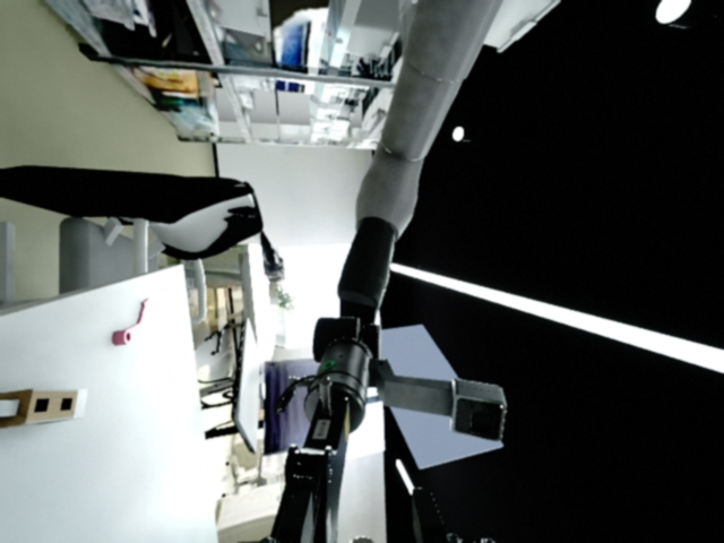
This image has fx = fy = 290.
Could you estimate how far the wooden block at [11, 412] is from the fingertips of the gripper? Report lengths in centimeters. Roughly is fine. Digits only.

31

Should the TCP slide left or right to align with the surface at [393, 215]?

right

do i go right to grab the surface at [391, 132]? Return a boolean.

True

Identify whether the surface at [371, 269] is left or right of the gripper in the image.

right

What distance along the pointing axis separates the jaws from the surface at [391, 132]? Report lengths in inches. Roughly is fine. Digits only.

12

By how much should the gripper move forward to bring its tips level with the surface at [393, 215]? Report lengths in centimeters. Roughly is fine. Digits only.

29

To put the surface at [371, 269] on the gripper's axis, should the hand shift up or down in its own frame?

up

